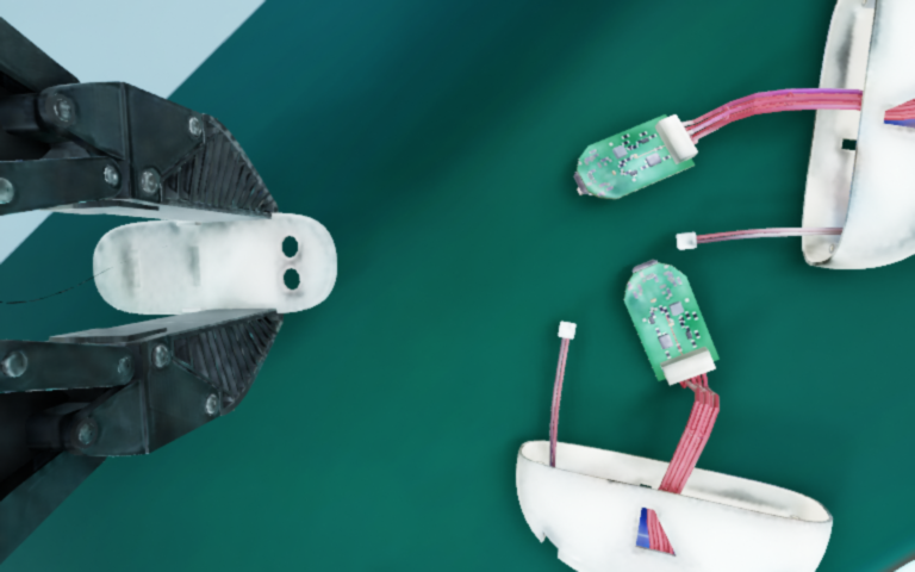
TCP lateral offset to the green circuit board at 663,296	Right: 5.4 in
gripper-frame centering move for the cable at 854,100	Right: 7.4 in and up: 1.9 in
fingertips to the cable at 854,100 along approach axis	0.4 in
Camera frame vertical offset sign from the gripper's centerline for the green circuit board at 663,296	Down
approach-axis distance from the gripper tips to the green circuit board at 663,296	1.0 in
